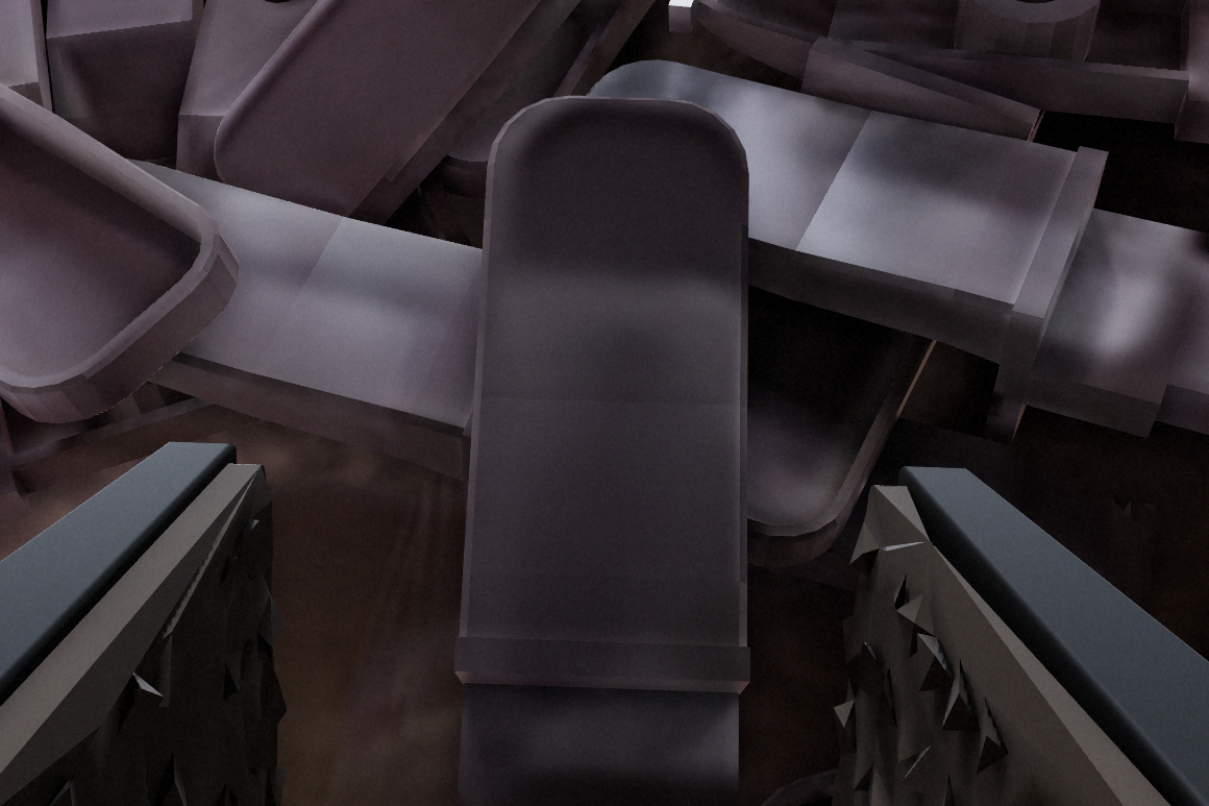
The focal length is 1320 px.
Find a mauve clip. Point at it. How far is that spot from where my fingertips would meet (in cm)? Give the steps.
Where the fingertips would meet: at (562, 659), depth ~ 8.3 cm
Mauve clip: at (614, 437), depth ~ 9.6 cm
Ahead = object depth - fingertip depth = 9.6 - 8.3 = 1.3 cm
Right of the fingertips ~ 0.4 cm
Down from the fingertips ~ -1.5 cm
Distance = sqrt(ahead**2 + right**2 + down**2) = sqrt(1.3**2 + 0.4**2 + (-1.5)**2) = 2.0 cm
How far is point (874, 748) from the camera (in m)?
0.07
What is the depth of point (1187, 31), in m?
0.12
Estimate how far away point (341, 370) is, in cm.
10.5
